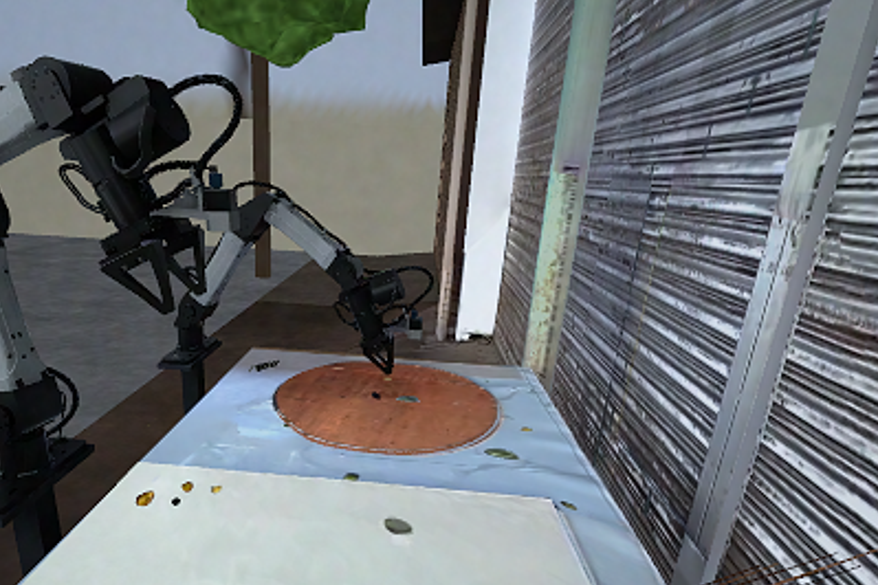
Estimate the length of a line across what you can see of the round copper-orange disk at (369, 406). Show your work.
Physical size ≈ 46.1 cm
Edges: (275, 401), (496, 415)
Apparent size = sqrt((496 - 275)^2 + (415 - 401)^2) = 221 px
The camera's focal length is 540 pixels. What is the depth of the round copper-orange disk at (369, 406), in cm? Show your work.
Depth = focal length * physical size / apparent size = 540 * 46.1 / 221 = 112.6 cm
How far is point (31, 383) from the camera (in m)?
0.738
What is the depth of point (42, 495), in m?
0.808
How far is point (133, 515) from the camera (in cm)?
73.3
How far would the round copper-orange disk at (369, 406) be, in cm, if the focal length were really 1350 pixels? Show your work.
Depth = focal length * physical size / apparent size = 1350 * 46.1 / 221 = 281.6 cm
